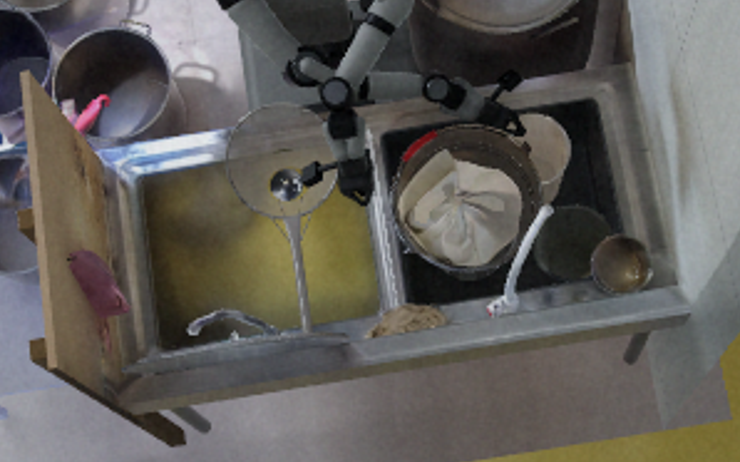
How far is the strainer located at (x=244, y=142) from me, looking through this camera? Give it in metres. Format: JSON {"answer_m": 3.55}
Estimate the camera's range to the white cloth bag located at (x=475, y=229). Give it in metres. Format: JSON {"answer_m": 3.39}
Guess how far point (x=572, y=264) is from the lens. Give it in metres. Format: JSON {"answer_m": 3.75}
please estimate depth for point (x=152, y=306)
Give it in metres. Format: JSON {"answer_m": 3.51}
